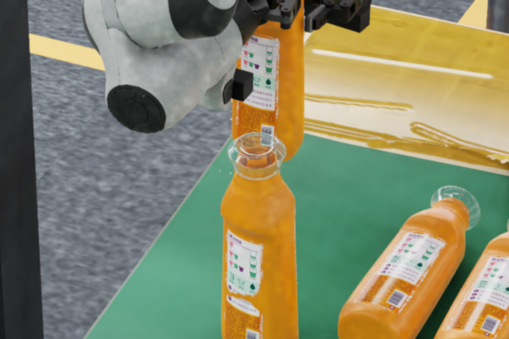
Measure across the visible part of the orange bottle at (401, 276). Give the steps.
Physical span ≈ 8.5 cm
Edge pixels: (377, 260), (438, 300)
Apparent span = √((438 - 377)² + (300 - 260)²) = 73 px
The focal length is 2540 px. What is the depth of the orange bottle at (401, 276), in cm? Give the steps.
Distance from the camera = focal length × physical span / apparent span = 2540 × 8.5 / 73 = 295.8 cm
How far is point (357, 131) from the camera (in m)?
3.27
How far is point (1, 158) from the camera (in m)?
3.55
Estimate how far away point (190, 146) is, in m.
4.48
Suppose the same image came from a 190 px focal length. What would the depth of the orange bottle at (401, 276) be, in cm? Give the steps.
Distance from the camera = focal length × physical span / apparent span = 190 × 8.5 / 73 = 22.1 cm
